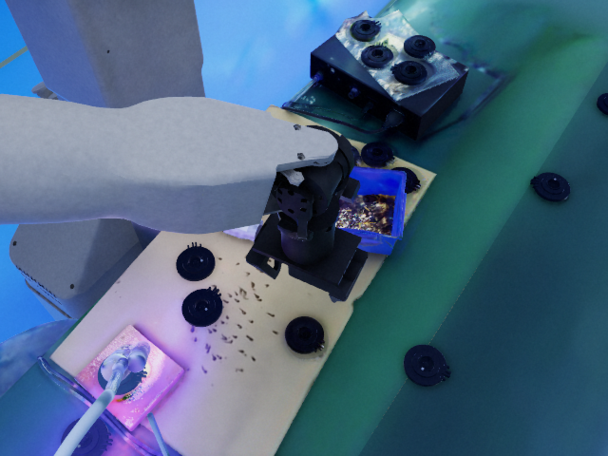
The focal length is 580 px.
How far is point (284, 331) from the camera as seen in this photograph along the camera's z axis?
76.1 centimetres

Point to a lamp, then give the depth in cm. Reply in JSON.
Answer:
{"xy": [132, 355], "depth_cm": 59.1}

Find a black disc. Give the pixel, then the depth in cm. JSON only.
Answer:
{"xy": [420, 371], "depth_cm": 72.5}

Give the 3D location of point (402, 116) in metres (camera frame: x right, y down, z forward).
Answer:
(0.158, -0.179, 0.930)

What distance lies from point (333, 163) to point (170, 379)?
14.32 inches

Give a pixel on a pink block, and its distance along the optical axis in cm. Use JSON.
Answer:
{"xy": [133, 402], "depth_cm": 69.4}

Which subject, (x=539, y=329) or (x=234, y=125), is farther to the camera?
(x=539, y=329)

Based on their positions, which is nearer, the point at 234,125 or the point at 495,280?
the point at 234,125

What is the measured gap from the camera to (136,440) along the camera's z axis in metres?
0.68

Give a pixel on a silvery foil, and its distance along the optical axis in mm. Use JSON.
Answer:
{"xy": [393, 32], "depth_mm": 1013}

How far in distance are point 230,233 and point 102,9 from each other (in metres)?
0.33

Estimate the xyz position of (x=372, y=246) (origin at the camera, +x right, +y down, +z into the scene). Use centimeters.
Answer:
(9.7, 2.6, 81.4)

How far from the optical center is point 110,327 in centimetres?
76.2

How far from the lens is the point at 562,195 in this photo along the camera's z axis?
2.904 feet

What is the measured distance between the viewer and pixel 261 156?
1.562 ft

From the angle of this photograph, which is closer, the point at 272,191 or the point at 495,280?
the point at 272,191

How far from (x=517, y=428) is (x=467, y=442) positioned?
2.52 inches

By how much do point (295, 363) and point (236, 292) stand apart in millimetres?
131

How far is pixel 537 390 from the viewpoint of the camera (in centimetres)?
72.3

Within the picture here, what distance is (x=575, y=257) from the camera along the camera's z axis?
2.729ft

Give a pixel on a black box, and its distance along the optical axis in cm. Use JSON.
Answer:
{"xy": [323, 66], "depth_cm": 98.4}

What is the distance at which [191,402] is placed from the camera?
0.71m
